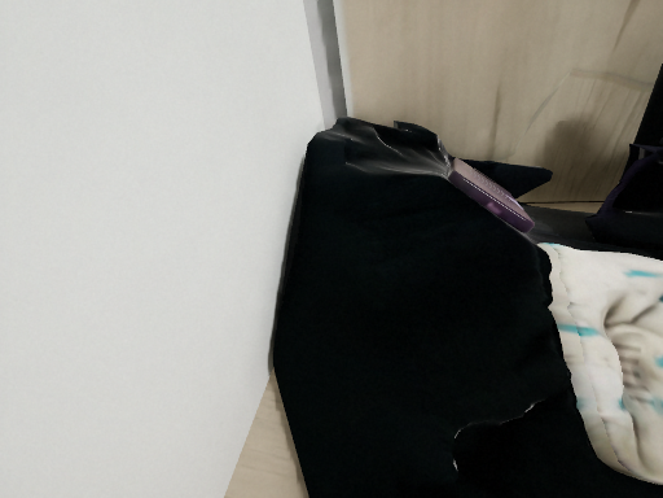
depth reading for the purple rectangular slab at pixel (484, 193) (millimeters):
239
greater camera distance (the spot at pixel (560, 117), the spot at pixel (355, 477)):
spot at pixel (560, 117)
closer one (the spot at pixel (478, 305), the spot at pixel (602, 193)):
spot at pixel (478, 305)
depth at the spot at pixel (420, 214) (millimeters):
260
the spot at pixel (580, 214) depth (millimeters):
296
